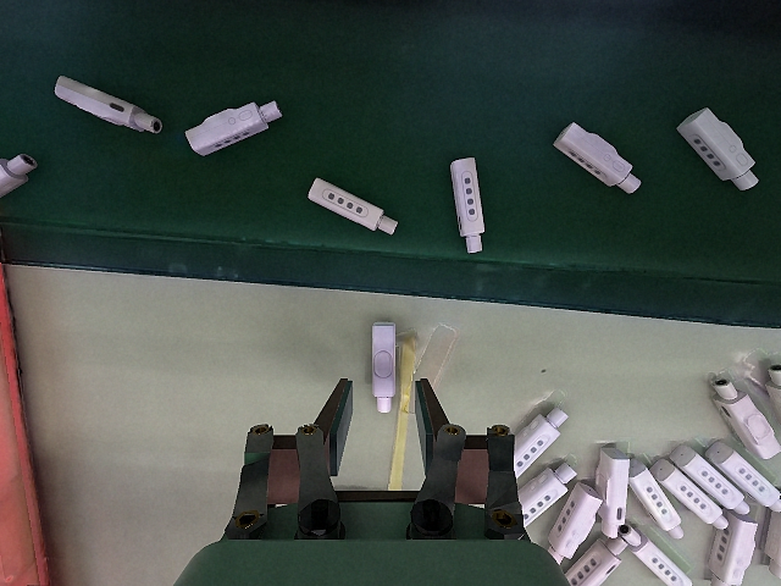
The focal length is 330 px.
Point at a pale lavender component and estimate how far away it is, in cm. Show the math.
Pixel: (383, 359)
Edge pixels: (383, 322), (383, 412)
Size in pixels = 412 − 322 = 90 px
Actual size ≈ 5.8 cm
Depth = focal length × actual size / size in pixels = 330 × 5.8 / 90 = 21.3 cm
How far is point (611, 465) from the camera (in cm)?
21.3
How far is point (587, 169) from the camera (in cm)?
21.0
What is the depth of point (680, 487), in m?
0.215
